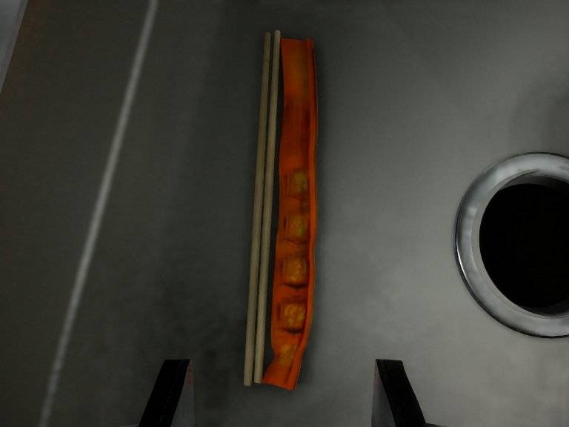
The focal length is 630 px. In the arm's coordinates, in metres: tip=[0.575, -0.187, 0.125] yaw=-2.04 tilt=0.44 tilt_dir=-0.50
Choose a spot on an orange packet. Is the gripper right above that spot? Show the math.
Orange packet: pixel (298, 308)
Where the gripper would land: (278, 346)
Gap right in the picture ≈ 0.012 m
Gap up in the picture ≈ 0.023 m
Picture right, in the arm's axes = (cos(yaw), sin(yaw)) = (cos(-2.04), sin(-2.04)) = (-0.452, -0.892)
Picture up, in the arm's axes = (-sin(yaw), cos(yaw)) = (0.892, -0.452)
Move = gap right · picture right + gap up · picture up = 0.012 · (-0.452, -0.892) + 0.023 · (0.892, -0.452) = (0.015, -0.021) m
Goal = tip + move = (0.575, -0.187) + (0.015, -0.021) = (0.590, -0.208) m
Distance to move = √(0.015² + (-0.021)²) = 0.026 m
Lined up (within 0.02 m)? 0.026 ≥ 0.02, so no
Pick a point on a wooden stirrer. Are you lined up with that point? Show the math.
Wooden stirrer: pixel (275, 81)
Where the gripper would land: (278, 346)
Gap right in the picture ≈ -0.004 m
Gap up in the picture ≈ 0.166 m
Picture right, in the arm's axes = (cos(yaw), sin(yaw)) = (cos(-2.04), sin(-2.04)) = (-0.452, -0.892)
Picture up, in the arm's axes = (-sin(yaw), cos(yaw)) = (0.892, -0.452)
Move = gap right · picture right + gap up · picture up = -0.004 · (-0.452, -0.892) + 0.166 · (0.892, -0.452) = (0.150, -0.071) m
Goal = tip + move = (0.575, -0.187) + (0.150, -0.071) = (0.725, -0.258) m
Distance to move = √(0.150² + (-0.071)²) = 0.166 m
Lined up (within 0.02 m)? 0.166 ≥ 0.02, so no
